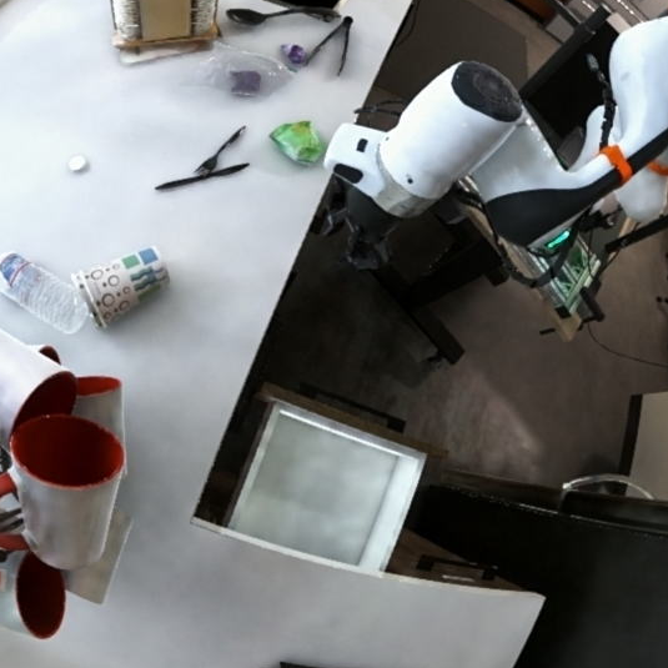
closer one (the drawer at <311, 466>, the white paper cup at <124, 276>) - The white paper cup
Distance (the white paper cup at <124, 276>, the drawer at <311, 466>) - 465 mm
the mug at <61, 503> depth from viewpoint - 211 mm
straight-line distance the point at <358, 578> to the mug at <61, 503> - 500 mm
